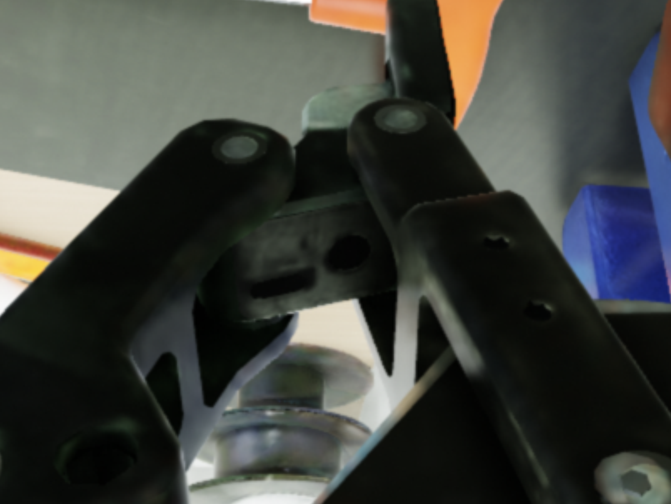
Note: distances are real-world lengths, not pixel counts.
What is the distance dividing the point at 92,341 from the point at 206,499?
948 millimetres

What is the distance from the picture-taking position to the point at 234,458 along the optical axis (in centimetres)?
100.1

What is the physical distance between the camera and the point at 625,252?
0.881 ft

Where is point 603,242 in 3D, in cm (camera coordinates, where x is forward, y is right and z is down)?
(26.9, 7.1, -0.2)

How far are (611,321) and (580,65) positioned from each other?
0.15m

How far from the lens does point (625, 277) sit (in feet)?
0.87

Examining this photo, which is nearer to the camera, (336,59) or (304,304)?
(304,304)

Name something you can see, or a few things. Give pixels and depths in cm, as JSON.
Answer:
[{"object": "long orange box", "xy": [32, 262], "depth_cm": 82.9}]

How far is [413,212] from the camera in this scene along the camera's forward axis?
9.6cm

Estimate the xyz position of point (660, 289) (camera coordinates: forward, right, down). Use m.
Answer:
(0.265, 0.085, 0.010)

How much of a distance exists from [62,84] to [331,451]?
0.81 m

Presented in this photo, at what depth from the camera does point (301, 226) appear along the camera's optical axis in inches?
4.45

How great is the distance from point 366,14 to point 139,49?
60 mm

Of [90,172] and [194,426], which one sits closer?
[194,426]

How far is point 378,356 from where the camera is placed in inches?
4.66

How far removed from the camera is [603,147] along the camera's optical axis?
0.27 meters

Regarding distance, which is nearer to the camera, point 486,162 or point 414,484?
point 414,484

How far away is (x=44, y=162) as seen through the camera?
0.27 m
